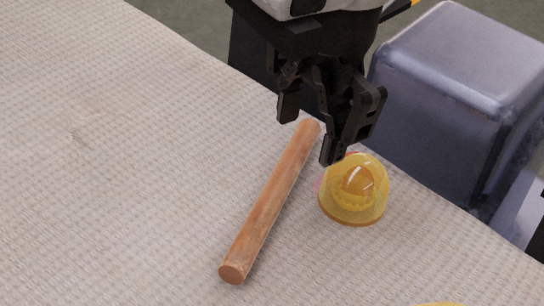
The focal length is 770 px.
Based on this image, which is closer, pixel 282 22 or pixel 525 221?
pixel 282 22

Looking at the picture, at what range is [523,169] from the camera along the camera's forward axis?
1.029 metres

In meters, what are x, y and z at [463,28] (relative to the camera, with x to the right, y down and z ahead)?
(0.260, -0.169, 1.041)

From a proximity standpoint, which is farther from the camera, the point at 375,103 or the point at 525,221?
the point at 525,221

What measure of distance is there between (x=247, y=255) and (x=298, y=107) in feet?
0.486

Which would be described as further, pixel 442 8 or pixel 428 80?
pixel 442 8

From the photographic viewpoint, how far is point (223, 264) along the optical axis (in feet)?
2.289

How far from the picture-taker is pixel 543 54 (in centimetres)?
101.7

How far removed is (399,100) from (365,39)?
39.9 centimetres

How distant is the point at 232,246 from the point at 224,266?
2.6 cm

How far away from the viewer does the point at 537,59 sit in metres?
1.007

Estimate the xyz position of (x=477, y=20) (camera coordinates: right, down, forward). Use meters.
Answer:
(0.284, -0.183, 1.060)

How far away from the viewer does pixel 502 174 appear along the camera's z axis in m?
1.019

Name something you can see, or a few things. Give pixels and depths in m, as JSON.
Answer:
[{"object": "translucent yellow dome toy", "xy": [349, 189], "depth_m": 0.762}, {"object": "brown wooden stick", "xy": [297, 155], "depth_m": 0.816}]

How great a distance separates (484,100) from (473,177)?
10.9cm

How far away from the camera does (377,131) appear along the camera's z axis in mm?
1048

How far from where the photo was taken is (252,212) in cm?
74.9

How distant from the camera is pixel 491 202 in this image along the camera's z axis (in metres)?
1.019
